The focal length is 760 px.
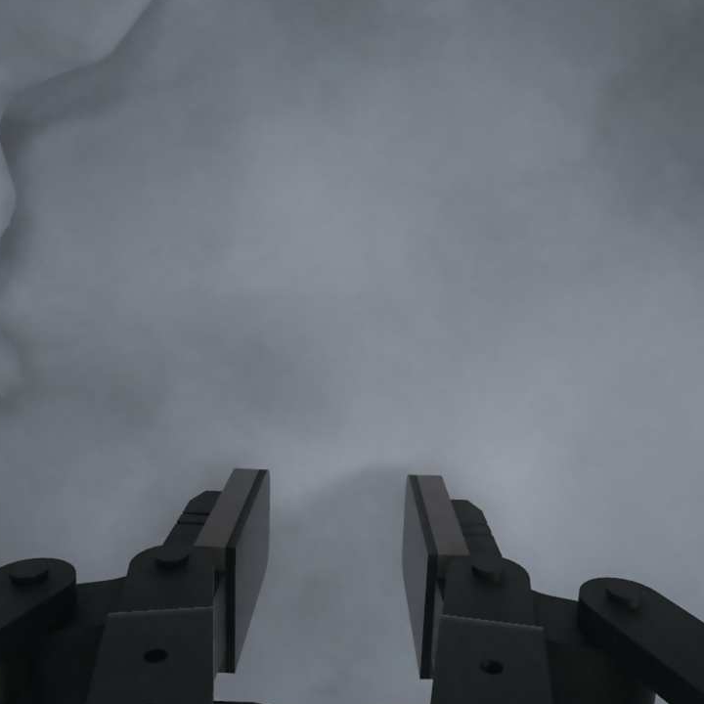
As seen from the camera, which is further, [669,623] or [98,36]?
[98,36]

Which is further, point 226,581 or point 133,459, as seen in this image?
point 133,459

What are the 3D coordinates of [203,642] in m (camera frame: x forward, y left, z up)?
(0.083, 0.016, -0.032)

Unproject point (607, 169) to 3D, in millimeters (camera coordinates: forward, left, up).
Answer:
(154, -52, 37)

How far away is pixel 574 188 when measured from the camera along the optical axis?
155mm

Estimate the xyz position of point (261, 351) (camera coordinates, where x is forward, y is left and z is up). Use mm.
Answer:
(170, 20, 0)

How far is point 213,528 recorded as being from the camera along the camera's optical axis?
0.408 feet

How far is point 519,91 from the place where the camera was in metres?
0.148

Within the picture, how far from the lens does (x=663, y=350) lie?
0.158 metres

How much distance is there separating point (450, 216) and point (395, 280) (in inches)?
0.68

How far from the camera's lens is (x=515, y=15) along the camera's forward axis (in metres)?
0.141

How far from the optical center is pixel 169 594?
0.336 ft

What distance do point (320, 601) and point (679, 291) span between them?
10.9 cm

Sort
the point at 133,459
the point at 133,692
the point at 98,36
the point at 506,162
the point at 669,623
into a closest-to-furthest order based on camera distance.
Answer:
the point at 133,692
the point at 669,623
the point at 98,36
the point at 506,162
the point at 133,459

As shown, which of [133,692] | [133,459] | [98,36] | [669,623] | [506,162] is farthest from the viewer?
[133,459]

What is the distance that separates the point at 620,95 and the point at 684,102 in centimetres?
1.2

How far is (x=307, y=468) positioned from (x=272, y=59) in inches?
3.57

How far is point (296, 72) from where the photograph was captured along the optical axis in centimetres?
15.2

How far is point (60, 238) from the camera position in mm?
165

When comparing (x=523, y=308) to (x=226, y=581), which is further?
(x=523, y=308)

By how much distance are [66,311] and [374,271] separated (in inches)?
2.64

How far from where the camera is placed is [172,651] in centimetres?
8.2

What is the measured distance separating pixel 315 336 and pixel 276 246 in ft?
0.070
